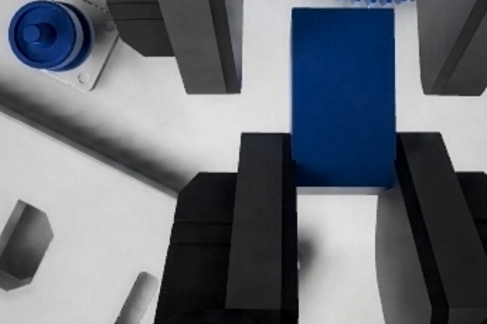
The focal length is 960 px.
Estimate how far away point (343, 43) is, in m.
0.11
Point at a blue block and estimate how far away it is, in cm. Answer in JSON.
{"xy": [340, 118], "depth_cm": 11.0}
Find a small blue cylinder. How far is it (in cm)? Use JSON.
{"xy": [44, 44], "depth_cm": 18.3}
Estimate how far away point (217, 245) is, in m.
0.10
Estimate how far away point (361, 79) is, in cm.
11.1
